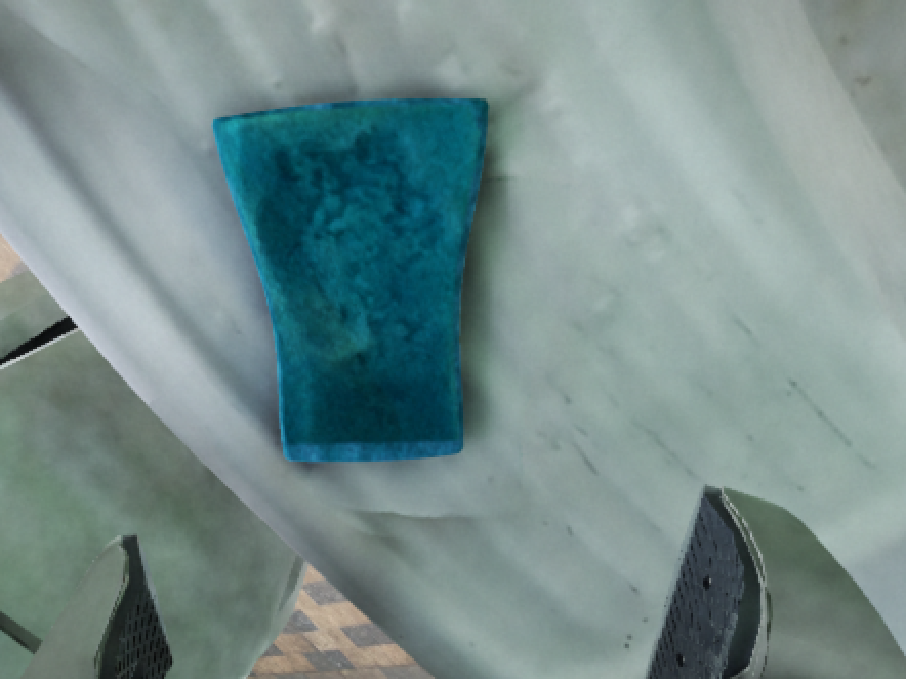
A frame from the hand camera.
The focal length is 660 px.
The side offset from the fingertips to the blue sponge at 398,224 works out to 0.4cm to the left.
The approach-axis offset between the TCP and the blue sponge is 10.0cm.
The TCP must translate sideways to align with the spot at 531,7, by 3.6cm to the right.
The horizontal offset in the image from the tool tip to the spot at 183,70 is 6.9cm to the left.
The distance separating the spot at 197,11 from the fingertips is 16.4cm.
Ignoring sideways offset, the spot at 531,7 is ahead of the fingertips along the gripper's axis by 13.3cm.
